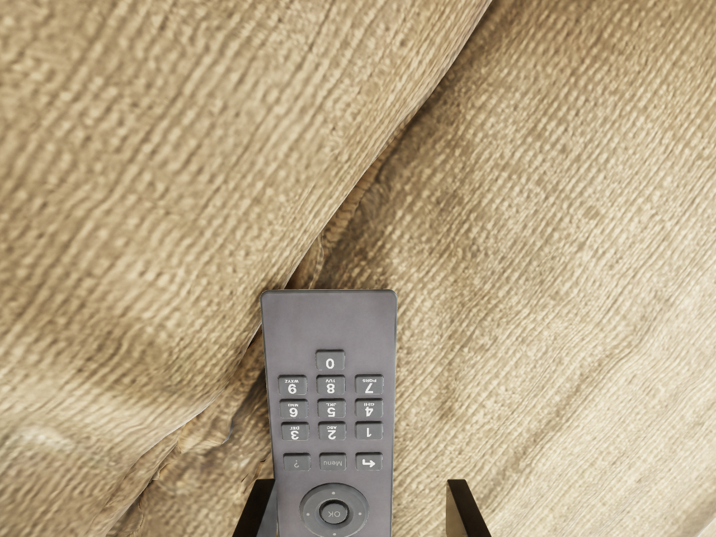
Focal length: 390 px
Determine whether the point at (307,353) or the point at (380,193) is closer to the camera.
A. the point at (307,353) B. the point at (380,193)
A.

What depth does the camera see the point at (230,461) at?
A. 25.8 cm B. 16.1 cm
B.

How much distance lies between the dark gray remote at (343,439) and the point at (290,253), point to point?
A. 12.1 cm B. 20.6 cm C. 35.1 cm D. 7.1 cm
D.

